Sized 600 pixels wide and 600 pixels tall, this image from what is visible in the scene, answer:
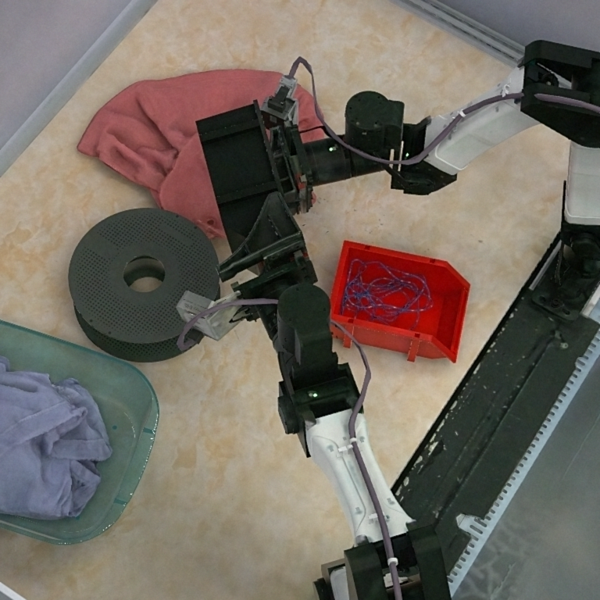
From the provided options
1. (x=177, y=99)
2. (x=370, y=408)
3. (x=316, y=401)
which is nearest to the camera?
(x=316, y=401)

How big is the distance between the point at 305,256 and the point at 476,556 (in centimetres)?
48.4

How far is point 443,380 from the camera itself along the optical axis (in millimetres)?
1944

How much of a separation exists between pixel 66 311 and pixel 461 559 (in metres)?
0.624

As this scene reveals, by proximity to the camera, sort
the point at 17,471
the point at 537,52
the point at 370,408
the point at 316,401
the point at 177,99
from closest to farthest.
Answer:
the point at 316,401
the point at 537,52
the point at 17,471
the point at 370,408
the point at 177,99

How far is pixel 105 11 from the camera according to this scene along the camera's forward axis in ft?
7.069

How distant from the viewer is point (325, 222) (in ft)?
6.705

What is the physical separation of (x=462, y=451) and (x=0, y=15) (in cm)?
83.1

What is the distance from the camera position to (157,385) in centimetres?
192.6

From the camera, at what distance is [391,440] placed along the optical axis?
6.246 ft

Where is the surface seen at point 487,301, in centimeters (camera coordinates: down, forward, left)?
(0.3, 199.8, -25.9)

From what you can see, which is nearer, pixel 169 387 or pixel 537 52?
pixel 537 52

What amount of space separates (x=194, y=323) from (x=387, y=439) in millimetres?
412

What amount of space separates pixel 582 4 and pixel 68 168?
778mm

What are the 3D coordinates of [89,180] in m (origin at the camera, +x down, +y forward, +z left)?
(-0.169, 2.060, 0.300)

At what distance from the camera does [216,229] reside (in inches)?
78.44

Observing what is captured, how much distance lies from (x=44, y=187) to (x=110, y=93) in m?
0.181

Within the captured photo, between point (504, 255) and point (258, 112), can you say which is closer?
point (258, 112)

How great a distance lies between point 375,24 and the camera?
2197mm

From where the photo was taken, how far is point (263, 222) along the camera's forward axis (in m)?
1.644

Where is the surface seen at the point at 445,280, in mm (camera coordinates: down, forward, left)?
(-26, 1961, -197)

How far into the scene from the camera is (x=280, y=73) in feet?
7.014
